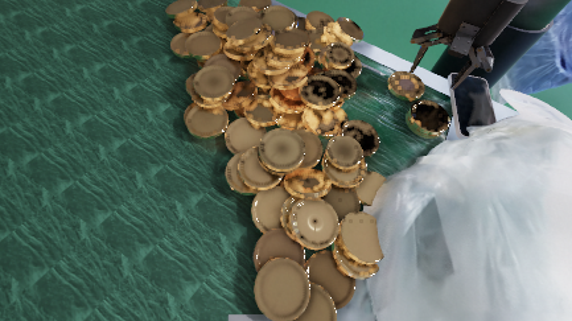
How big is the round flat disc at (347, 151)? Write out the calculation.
Real size ~ 6.1 cm
Opposite edges: (326, 151), (363, 151)
Size in the image = 363 - 326 = 37 px
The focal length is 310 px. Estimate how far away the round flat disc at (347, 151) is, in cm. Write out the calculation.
Distance from the camera = focal length * real size / size in the image = 310 * 6.1 / 37 = 51.1 cm
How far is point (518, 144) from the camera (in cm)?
51.2
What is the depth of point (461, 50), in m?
0.490
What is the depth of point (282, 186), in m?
0.489
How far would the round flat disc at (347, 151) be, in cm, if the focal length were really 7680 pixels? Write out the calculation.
Distance from the camera = focal length * real size / size in the image = 7680 * 6.1 / 37 = 1266.2 cm
